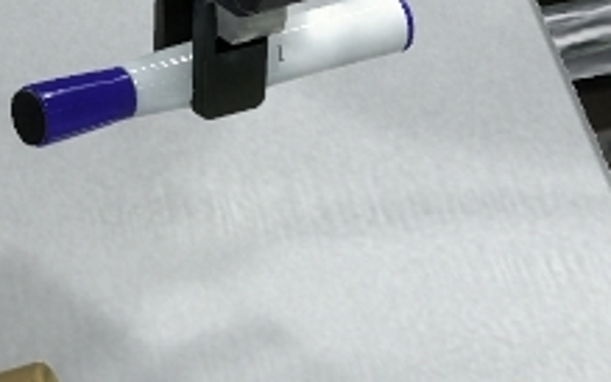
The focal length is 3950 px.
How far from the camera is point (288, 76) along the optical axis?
1144 millimetres

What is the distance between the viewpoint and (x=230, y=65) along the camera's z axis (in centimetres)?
112.1

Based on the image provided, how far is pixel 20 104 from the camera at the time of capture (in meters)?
1.10

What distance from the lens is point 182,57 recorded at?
1.12 meters

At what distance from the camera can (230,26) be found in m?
1.10
